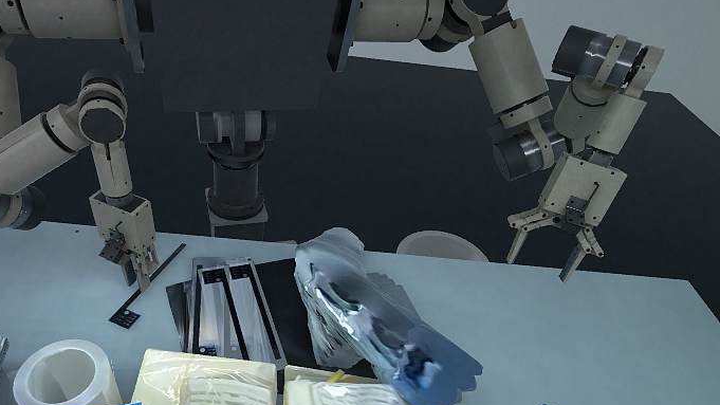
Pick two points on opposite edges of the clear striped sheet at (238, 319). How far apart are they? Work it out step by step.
Physical span ≈ 10.4 cm
Edge pixels: (210, 326), (269, 312)
Span in the image = √((269 - 210)² + (326 - 312)²) = 61 px
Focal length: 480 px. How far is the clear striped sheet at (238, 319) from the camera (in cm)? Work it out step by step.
Depth = focal length · physical span / span in the image = 480 · 10.4 / 61 = 81.8 cm
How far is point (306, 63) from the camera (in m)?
0.844
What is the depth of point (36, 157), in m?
0.653
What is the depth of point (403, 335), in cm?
70.6
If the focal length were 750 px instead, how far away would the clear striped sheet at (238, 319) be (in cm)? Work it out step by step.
Depth = focal length · physical span / span in the image = 750 · 10.4 / 61 = 127.9 cm
